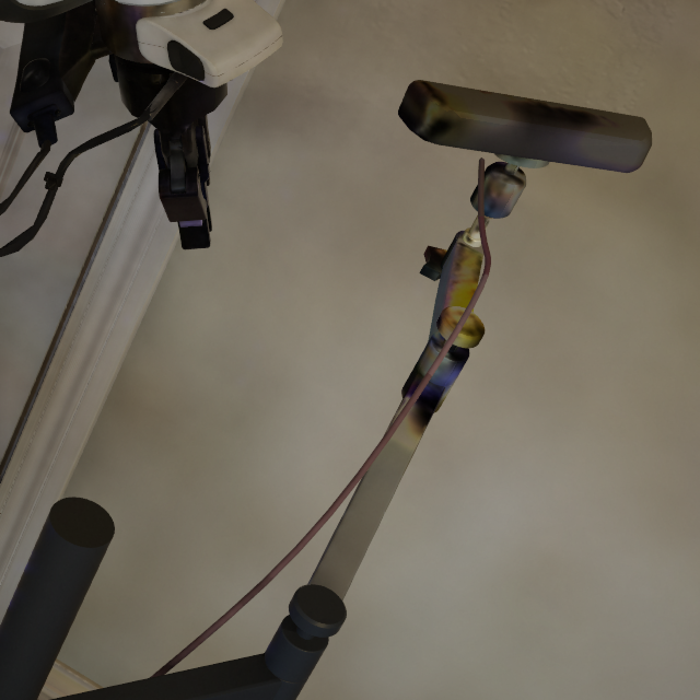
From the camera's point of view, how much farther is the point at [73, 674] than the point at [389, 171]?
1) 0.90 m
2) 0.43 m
2
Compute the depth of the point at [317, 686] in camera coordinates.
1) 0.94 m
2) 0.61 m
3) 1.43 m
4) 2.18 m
4
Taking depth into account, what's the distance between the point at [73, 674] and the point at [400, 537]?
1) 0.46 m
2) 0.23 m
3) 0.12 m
1
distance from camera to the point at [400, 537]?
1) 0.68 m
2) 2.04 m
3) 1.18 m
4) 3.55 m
2
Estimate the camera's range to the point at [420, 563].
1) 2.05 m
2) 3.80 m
1
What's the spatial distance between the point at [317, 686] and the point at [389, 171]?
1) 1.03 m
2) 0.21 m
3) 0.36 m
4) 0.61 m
4
